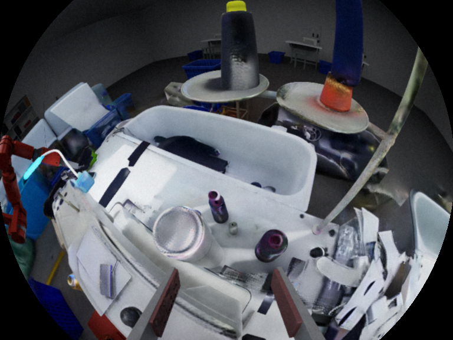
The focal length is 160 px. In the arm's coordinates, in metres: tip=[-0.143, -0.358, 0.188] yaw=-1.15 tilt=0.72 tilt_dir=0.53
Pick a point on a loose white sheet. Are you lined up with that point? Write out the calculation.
Loose white sheet: at (92, 264)
Spot straight below the gripper: (236, 277)
Error right in the image ≈ -0.157 m
Error up in the image ≈ -0.013 m, ignoring height (the point only appears above the landing spot because of the viewpoint)
Image right, in the arm's axes = (cos(yaw), sin(yaw)) = (cos(-1.15), sin(-1.15)) = (0.408, -0.913)
Image up, in the arm's axes = (-sin(yaw), cos(yaw)) = (0.913, 0.408)
Move = error right · image right + error up · image up = -0.157 · (0.408, -0.913) + (-0.013) · (0.913, 0.408) = (-0.076, 0.138) m
New position = tip + move = (-0.143, -0.358) + (-0.076, 0.138) = (-0.219, -0.220) m
Distance to move = √((-0.076)² + 0.138²) = 0.158 m
Lined up (within 0.02 m)? 0.158 ≥ 0.02, so no
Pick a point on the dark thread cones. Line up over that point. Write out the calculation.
Dark thread cones: at (278, 239)
Spot straight below the gripper: (236, 277)
Error right in the image ≈ 0.074 m
Error up in the image ≈ 0.058 m
Image right, in the arm's axes = (cos(yaw), sin(yaw)) = (cos(-1.15), sin(-1.15)) = (0.408, -0.913)
Image up, in the arm's axes = (-sin(yaw), cos(yaw)) = (0.913, 0.408)
Move = error right · image right + error up · image up = 0.074 · (0.408, -0.913) + 0.058 · (0.913, 0.408) = (0.083, -0.044) m
New position = tip + move = (-0.143, -0.358) + (0.083, -0.044) = (-0.060, -0.402) m
Distance to move = √(0.083² + (-0.044)²) = 0.094 m
Lined up before moving (within 0.02 m)? 0.094 ≥ 0.02, so no
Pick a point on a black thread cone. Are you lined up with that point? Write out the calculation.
Black thread cone: at (238, 54)
Spot straight below the gripper: (236, 277)
Error right in the image ≈ 0.023 m
Error up in the image ≈ 0.180 m
Image right, in the arm's axes = (cos(yaw), sin(yaw)) = (cos(-1.15), sin(-1.15)) = (0.408, -0.913)
Image up, in the arm's axes = (-sin(yaw), cos(yaw)) = (0.913, 0.408)
Move = error right · image right + error up · image up = 0.023 · (0.408, -0.913) + 0.180 · (0.913, 0.408) = (0.174, 0.052) m
New position = tip + move = (-0.143, -0.358) + (0.174, 0.052) = (0.031, -0.306) m
Distance to move = √(0.174² + 0.052²) = 0.182 m
Lined up (within 0.02 m)? 0.182 ≥ 0.02, so no
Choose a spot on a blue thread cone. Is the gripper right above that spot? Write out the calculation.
Blue thread cone: at (338, 80)
Spot straight below the gripper: (236, 277)
Error right in the image ≈ 0.117 m
Error up in the image ≈ 0.136 m
Image right, in the arm's axes = (cos(yaw), sin(yaw)) = (cos(-1.15), sin(-1.15)) = (0.408, -0.913)
Image up, in the arm's axes = (-sin(yaw), cos(yaw)) = (0.913, 0.408)
Move = error right · image right + error up · image up = 0.117 · (0.408, -0.913) + 0.136 · (0.913, 0.408) = (0.172, -0.051) m
New position = tip + move = (-0.143, -0.358) + (0.172, -0.051) = (0.029, -0.409) m
Distance to move = √(0.172² + (-0.051)²) = 0.179 m
Lined up (within 0.02 m)? 0.179 ≥ 0.02, so no
